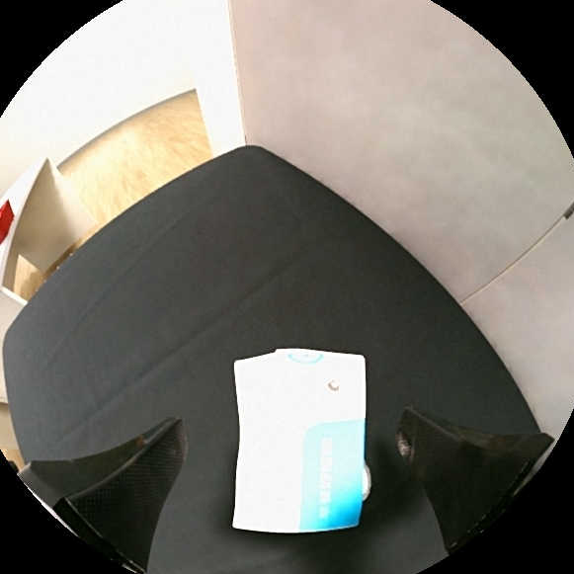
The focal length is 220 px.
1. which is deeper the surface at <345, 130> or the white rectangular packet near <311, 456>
surface at <345, 130>
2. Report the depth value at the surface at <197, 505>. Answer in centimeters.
10.8
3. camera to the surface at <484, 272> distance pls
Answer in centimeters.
15.1
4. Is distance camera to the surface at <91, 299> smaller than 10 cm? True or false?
false
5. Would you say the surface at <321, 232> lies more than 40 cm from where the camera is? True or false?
false
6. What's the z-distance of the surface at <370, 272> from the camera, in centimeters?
20.4
